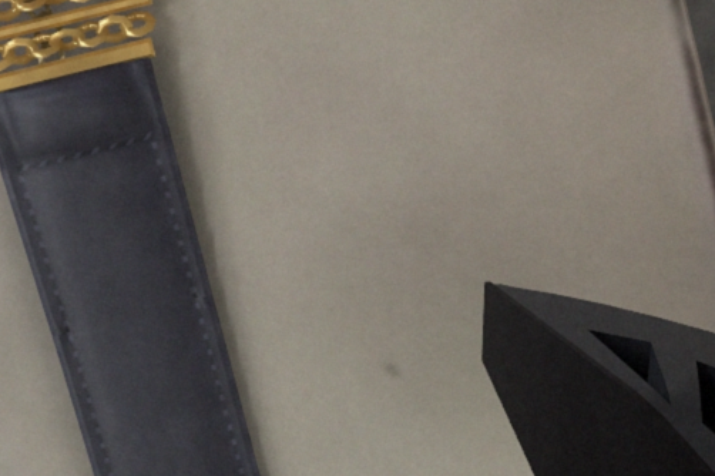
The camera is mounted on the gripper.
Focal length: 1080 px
The off-center distance of the dark navy strap at (69,170) from the gripper centerline is 0.030 metres to the left.
The gap between the jaw tips and the point at (40,13) is about 0.107 metres.
From the hand's current position, the point at (79,258) is to the left.
Counting only the direction the gripper points, the dark navy strap at (69,170) is ahead of the jaw tips by 0.087 metres.
Moving straight along its axis, the tool tip reaches the level of the point at (79,258) after 0.086 metres.
